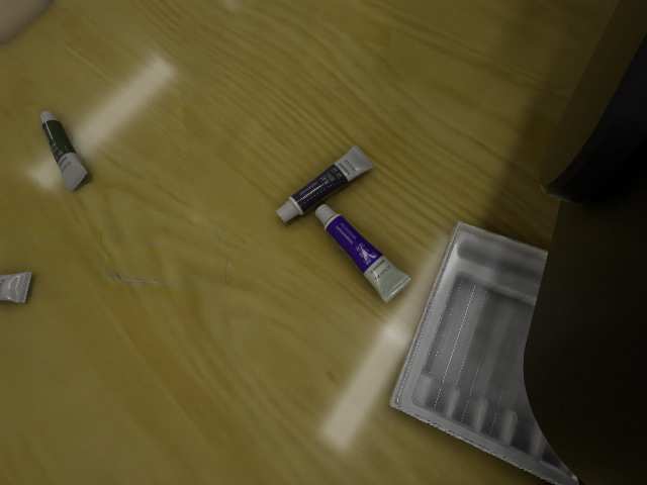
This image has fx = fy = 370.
Is the dark blue paint tube at (x=350, y=170) or the spot at pixel (x=32, y=136) the nearer one? The dark blue paint tube at (x=350, y=170)
How far off is the spot at pixel (x=260, y=483) from whoever took this picture (centimeters)? Roughly is fine. 18 cm
From this vantage point, how far off is the spot at pixel (x=121, y=233) (centimeters)? Roughly is fine. 23 cm
How far is the spot at pixel (x=616, y=279) from where the picture was taken (centimeters)? Roughly is fine. 7 cm
If you stretched a string from the violet blue paint tube at (x=360, y=253) straight to the spot at pixel (x=616, y=279), how long would it be (centimeters)? Roughly is fine. 13 cm
For the violet blue paint tube at (x=360, y=253) and the spot at pixel (x=548, y=36), whose distance to the camera is larger? The spot at pixel (x=548, y=36)
Can you estimate how far the spot at pixel (x=548, y=36) is from the dark blue paint tube at (x=350, y=170) (centimeters)? Roughly is fine. 16 cm
quick q: the spot at pixel (x=141, y=116) under 10 cm from the cam? No
